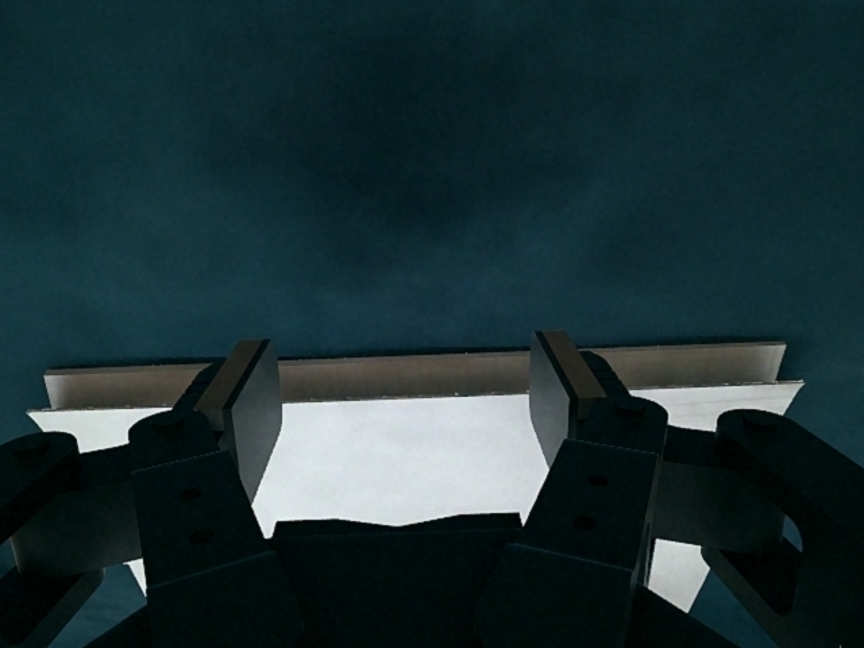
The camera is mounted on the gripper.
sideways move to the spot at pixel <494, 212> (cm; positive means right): 2.2
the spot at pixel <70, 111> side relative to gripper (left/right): left
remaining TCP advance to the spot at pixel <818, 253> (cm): 3.1
